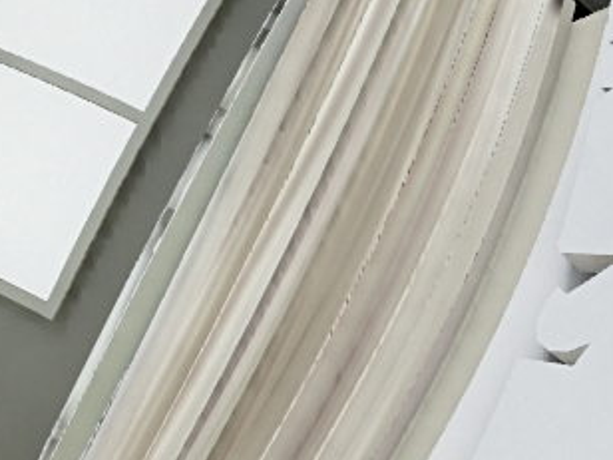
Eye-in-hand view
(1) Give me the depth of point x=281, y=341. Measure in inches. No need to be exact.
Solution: 13
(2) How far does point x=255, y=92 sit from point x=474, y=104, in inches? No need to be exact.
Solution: 6
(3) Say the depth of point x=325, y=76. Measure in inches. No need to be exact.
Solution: 14
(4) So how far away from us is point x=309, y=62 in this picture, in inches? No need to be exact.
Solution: 14
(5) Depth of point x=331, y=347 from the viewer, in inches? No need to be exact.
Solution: 14
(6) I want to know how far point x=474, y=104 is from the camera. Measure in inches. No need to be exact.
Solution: 15
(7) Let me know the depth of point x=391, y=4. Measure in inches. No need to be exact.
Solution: 14
